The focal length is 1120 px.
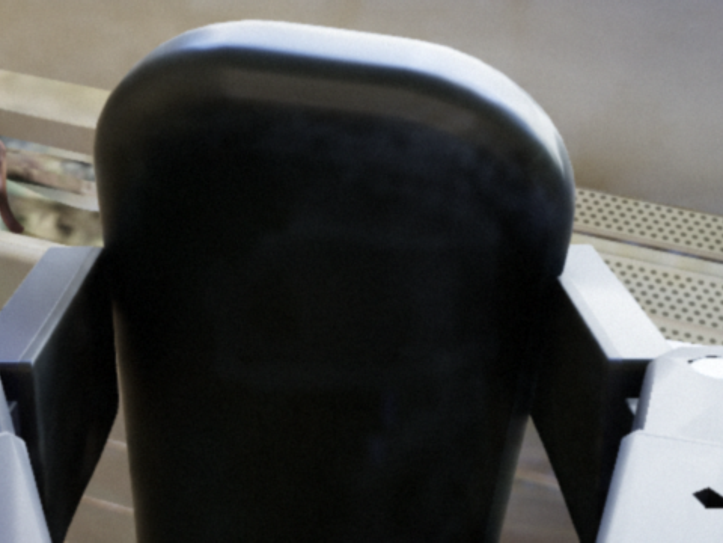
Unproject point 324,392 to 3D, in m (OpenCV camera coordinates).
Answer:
(-0.004, 0.014, 0.133)

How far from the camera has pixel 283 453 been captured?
14.0 centimetres

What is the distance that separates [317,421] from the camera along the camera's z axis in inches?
5.35

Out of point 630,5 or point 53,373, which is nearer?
point 53,373

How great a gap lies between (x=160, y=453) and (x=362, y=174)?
0.175 feet

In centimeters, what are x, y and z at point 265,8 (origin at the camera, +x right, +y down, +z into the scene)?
(-4.6, -12.6, 53.2)

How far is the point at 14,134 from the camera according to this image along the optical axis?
0.655m

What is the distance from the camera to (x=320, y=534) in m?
0.147

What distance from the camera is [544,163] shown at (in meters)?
0.112

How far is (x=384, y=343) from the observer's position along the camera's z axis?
0.416 feet

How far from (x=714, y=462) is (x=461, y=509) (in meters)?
0.076

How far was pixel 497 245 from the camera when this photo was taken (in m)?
0.116

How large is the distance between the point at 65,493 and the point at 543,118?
0.061 meters

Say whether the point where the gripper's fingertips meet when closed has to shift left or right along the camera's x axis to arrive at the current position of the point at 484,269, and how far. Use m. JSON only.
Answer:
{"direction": "right", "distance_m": 0.018}

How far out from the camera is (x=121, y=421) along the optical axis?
59.1cm

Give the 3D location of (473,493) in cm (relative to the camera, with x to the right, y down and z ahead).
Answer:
(1.4, 2.8, 14.0)

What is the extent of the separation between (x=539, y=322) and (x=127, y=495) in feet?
1.855

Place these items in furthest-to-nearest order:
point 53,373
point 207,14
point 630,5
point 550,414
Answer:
point 207,14 → point 630,5 → point 550,414 → point 53,373

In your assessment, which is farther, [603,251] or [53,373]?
[603,251]

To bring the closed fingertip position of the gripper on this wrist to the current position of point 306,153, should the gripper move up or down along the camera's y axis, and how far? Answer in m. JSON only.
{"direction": "up", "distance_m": 0.018}

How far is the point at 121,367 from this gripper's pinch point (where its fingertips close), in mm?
27

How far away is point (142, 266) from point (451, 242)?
1.42 inches

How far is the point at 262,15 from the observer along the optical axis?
0.536 m

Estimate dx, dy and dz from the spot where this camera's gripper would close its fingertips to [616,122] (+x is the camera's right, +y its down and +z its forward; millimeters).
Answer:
(123, -75, 383)

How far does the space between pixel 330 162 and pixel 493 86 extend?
0.059 feet

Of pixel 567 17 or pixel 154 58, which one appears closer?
pixel 154 58

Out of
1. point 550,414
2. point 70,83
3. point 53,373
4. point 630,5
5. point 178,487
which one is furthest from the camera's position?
point 70,83
